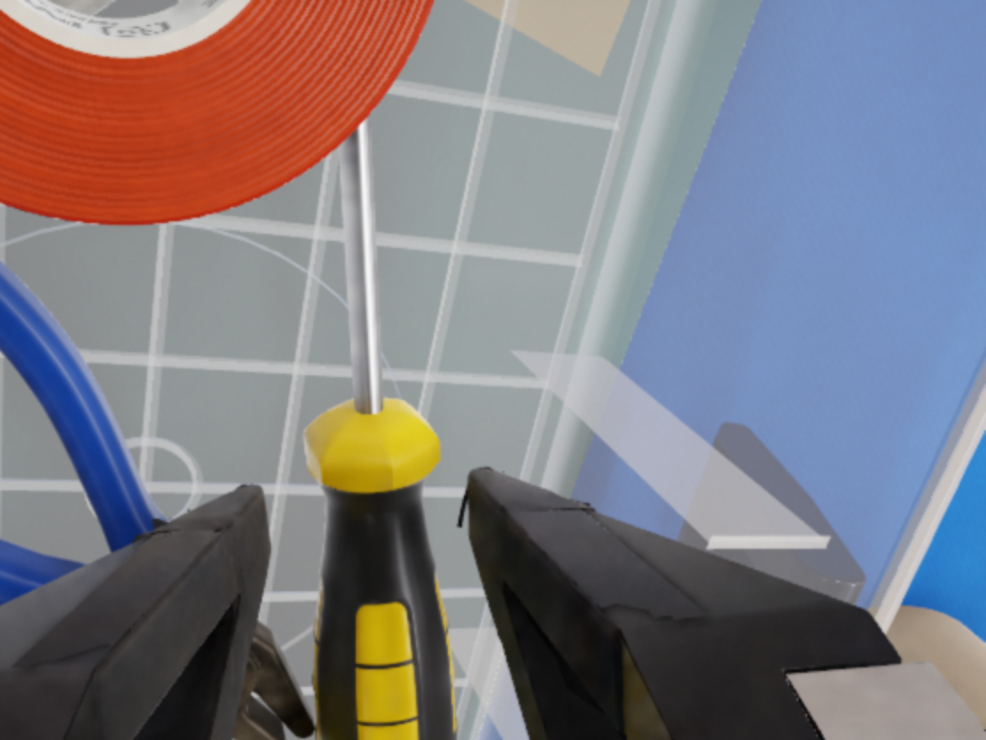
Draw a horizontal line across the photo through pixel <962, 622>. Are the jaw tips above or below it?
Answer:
above
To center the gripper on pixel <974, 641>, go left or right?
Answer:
right
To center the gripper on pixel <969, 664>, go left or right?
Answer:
right
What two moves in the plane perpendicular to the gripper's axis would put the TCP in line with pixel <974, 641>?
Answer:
right by 5.9 inches; down by 3.2 inches
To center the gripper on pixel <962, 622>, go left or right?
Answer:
right
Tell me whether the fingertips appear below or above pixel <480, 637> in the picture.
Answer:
above
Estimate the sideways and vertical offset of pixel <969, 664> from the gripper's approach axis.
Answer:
right by 5.5 inches; down by 2.9 inches
